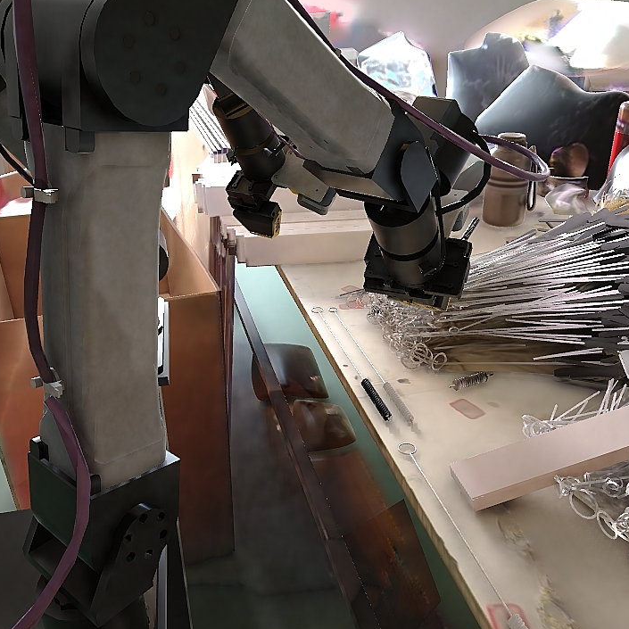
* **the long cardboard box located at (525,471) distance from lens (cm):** 58.3
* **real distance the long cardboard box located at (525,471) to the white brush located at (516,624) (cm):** 14.6
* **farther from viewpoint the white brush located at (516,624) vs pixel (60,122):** white brush located at (516,624)
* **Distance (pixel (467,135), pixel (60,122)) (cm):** 37.0
